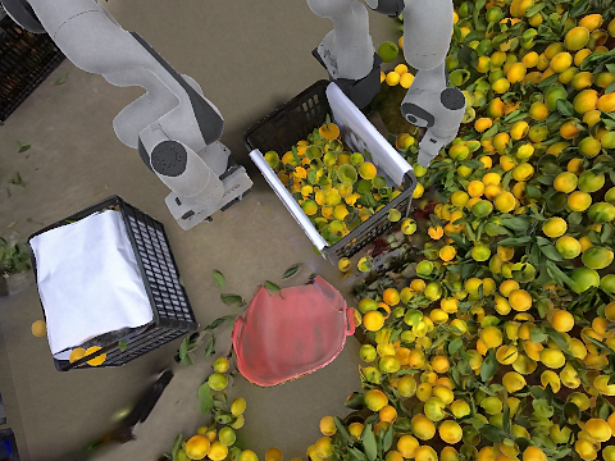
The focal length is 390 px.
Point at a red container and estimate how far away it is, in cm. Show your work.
Pixel: (278, 334)
Edge pixels: (252, 384), (326, 280)
Apparent span = sqrt((326 - 252)^2 + (384 - 280)^2) = 128 px
True span: about 43.8 cm
Distance from the camera = focal length * true span / apparent span = 390 * 43.8 / 128 = 133.5 cm
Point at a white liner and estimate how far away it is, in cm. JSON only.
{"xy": [288, 199], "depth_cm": 121.2}
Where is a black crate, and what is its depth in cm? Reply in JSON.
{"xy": [294, 103], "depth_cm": 129.7}
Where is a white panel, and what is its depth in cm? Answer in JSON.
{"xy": [352, 131], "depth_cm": 135.7}
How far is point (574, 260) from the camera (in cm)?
113.0
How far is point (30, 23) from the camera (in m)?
0.795
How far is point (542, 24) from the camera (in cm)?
131.5
